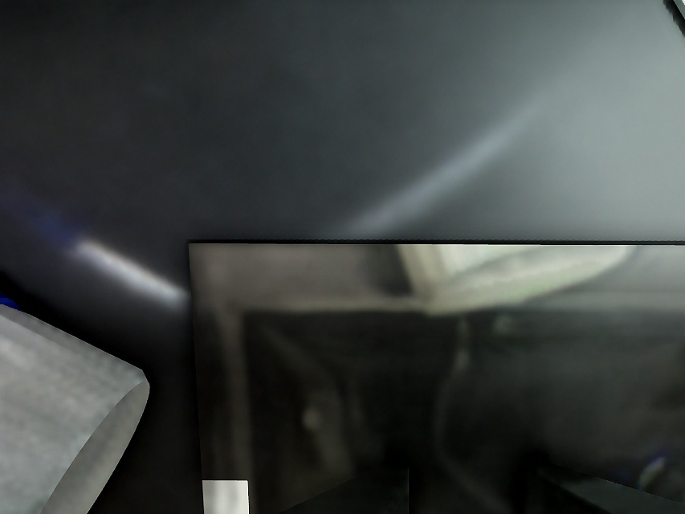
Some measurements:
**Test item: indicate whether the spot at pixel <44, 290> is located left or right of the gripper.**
That's left.

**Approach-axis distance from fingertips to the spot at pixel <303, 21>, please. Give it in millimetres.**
8 millimetres in the pointing direction.

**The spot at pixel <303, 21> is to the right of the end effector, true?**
no

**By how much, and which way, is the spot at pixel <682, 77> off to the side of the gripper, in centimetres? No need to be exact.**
That's 3 centimetres right.

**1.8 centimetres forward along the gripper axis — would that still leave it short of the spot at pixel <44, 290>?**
no

